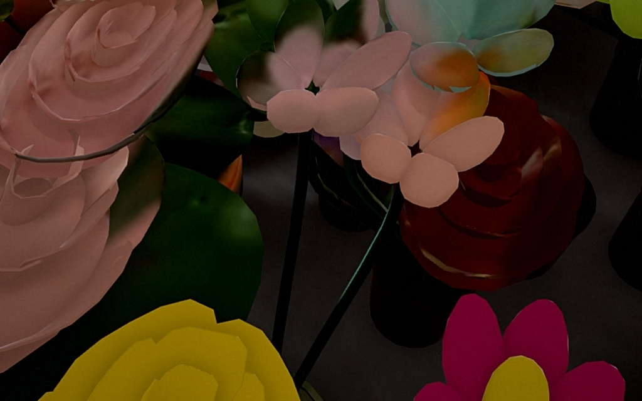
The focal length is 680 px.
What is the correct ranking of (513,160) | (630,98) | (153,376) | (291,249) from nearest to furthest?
(153,376)
(291,249)
(513,160)
(630,98)

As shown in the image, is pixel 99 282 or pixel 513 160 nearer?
pixel 99 282

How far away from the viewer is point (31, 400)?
16.8cm

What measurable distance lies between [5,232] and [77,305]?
0.027 meters

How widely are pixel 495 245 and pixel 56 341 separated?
0.152 meters

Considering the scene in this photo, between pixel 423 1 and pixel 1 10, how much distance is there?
0.169m

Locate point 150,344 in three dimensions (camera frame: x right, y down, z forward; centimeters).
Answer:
(-3.9, 3.3, 15.7)

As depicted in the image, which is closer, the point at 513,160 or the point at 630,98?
the point at 513,160

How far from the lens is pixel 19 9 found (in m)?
0.292

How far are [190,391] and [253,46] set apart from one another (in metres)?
0.112

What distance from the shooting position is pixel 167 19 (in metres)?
0.199

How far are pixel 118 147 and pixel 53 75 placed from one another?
0.033 metres

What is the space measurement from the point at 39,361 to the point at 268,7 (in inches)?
4.78

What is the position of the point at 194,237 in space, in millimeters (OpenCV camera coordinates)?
(-36, 10, 191)

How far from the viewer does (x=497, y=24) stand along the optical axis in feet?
0.680

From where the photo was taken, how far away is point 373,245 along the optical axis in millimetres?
212

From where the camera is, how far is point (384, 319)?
307 mm

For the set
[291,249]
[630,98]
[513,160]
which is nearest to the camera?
[291,249]

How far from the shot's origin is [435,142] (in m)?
0.187

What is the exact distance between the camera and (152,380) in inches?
6.12

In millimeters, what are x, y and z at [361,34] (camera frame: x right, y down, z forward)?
(12, -48, 195)

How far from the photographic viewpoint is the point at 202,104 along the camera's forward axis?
0.254 metres

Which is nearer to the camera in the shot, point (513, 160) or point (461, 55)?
point (461, 55)
